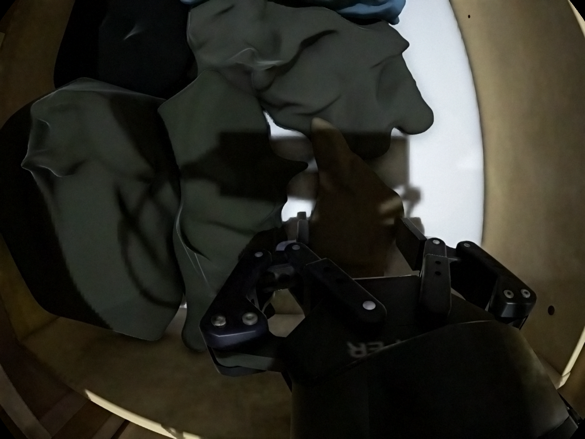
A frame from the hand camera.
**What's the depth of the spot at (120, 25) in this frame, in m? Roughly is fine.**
Approximately 0.11 metres

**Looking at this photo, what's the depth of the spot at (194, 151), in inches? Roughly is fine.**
Approximately 6 inches

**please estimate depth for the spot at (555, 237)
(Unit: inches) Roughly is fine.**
Approximately 4 inches

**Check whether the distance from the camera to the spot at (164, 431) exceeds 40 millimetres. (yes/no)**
Yes

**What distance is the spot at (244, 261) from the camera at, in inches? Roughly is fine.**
Approximately 4 inches

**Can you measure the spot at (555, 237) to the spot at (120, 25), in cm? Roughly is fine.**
Approximately 35 centimetres

